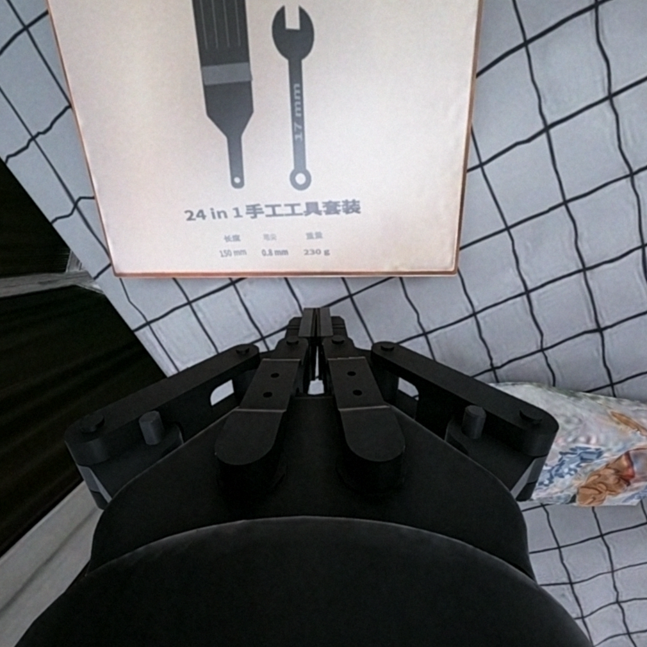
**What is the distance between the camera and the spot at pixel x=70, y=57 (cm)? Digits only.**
14.7

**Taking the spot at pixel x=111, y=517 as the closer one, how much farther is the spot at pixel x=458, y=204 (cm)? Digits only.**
9.8

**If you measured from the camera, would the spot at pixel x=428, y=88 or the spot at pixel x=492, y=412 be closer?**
spot at pixel x=492, y=412

